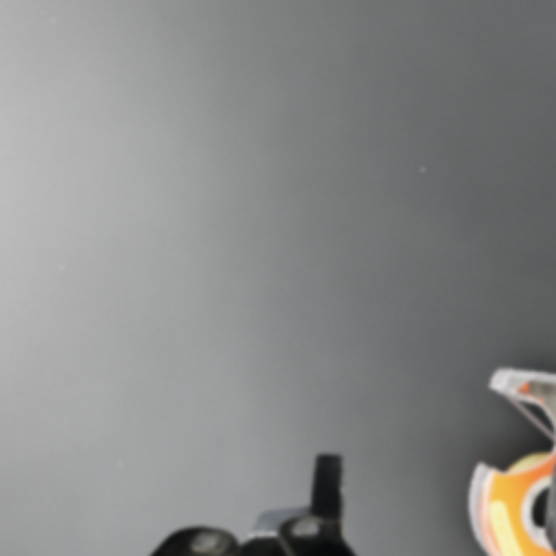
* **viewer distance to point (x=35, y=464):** 25.7 cm
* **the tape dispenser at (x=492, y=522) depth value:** 22.5 cm
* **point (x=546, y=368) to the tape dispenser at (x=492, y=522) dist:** 6.9 cm
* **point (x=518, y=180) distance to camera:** 25.3 cm
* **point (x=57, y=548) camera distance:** 25.3 cm
